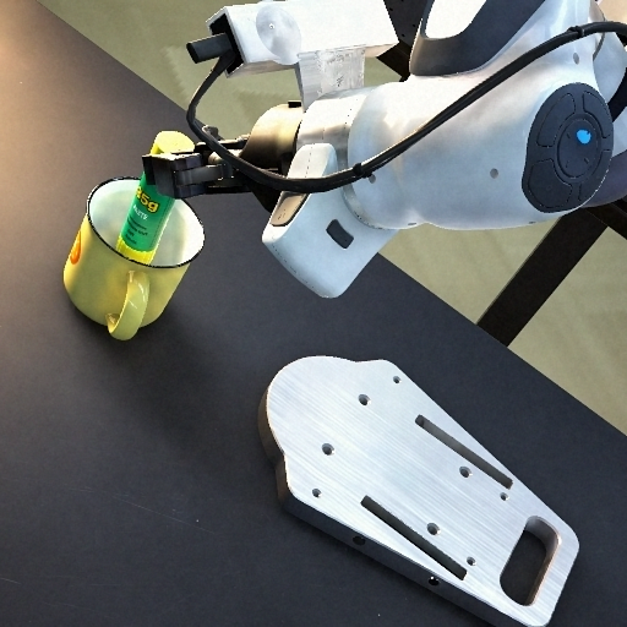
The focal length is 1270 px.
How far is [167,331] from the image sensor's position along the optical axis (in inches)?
40.73

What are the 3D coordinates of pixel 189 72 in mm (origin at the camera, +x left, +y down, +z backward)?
(250, -484, -2549)

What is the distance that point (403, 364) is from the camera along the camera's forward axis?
113.0cm

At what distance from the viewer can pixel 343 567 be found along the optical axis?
954 millimetres

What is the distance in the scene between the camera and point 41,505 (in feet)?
2.880

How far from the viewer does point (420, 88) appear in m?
0.724

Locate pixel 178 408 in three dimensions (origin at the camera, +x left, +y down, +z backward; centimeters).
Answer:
(10.5, 7.4, -98.6)

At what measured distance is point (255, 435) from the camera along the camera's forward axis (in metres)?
1.002

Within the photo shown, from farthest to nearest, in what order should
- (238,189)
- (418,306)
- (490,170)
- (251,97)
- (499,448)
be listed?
(251,97) > (418,306) > (499,448) > (238,189) > (490,170)

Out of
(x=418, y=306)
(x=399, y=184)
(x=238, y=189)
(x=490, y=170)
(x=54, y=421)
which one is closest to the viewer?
(x=490, y=170)

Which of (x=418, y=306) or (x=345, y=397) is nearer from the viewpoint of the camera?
(x=345, y=397)

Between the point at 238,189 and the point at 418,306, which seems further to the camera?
the point at 418,306

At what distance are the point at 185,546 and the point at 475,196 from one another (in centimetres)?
36.4

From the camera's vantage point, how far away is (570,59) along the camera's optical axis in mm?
693

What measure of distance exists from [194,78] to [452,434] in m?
1.621

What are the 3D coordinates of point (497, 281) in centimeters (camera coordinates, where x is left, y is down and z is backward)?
(-36.8, -6.5, -253.3)

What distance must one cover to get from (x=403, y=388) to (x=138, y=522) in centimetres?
28.0

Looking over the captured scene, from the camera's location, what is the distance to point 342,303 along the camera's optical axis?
3.768 ft

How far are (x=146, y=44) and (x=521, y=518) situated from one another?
68.71 inches

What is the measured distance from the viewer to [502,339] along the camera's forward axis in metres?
1.984

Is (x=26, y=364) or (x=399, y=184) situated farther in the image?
(x=26, y=364)

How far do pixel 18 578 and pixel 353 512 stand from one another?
261 millimetres

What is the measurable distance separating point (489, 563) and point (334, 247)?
0.350 meters
